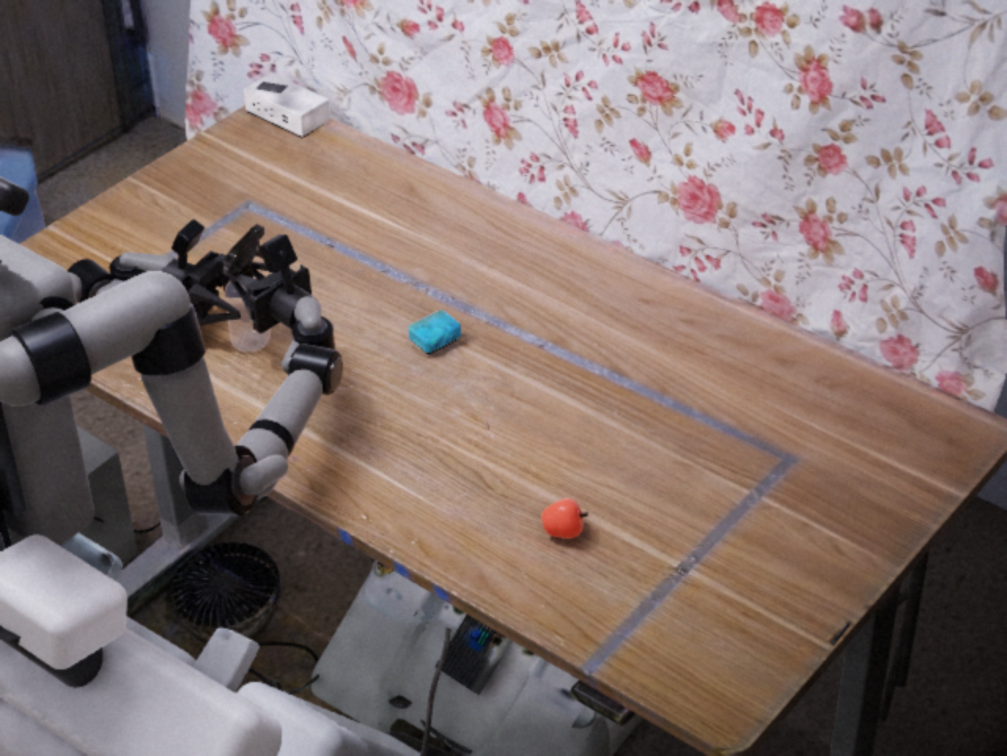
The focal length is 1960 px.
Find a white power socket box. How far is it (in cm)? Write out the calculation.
Location: (260, 96)
Edge pixels: (247, 86), (323, 122)
Size in pixels = sqrt((323 - 247)^2 + (122 - 86)^2) = 84 px
Actual size: about 15.0 cm
Distance = focal length * actual size / size in pixels = 1960 * 15.0 / 84 = 350.0 cm
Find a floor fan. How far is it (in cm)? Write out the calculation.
Location: (230, 597)
Edge pixels: (170, 597), (281, 586)
Size in pixels = sqrt((281 - 170)^2 + (597 - 586)^2) = 112 px
Actual size: about 21.2 cm
Distance = focal length * actual size / size in pixels = 1960 * 21.2 / 112 = 371.0 cm
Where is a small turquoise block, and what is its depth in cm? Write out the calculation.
Location: (428, 331)
Edge pixels: (414, 342), (457, 321)
Size in pixels = sqrt((457 - 414)^2 + (342 - 321)^2) = 48 px
Actual size: about 7.2 cm
Distance = focal length * actual size / size in pixels = 1960 * 7.2 / 48 = 294.0 cm
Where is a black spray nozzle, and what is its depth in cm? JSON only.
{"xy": [244, 254], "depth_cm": 283.7}
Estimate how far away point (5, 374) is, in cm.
222.3
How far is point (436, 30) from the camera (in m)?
3.149
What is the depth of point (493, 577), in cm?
257.2
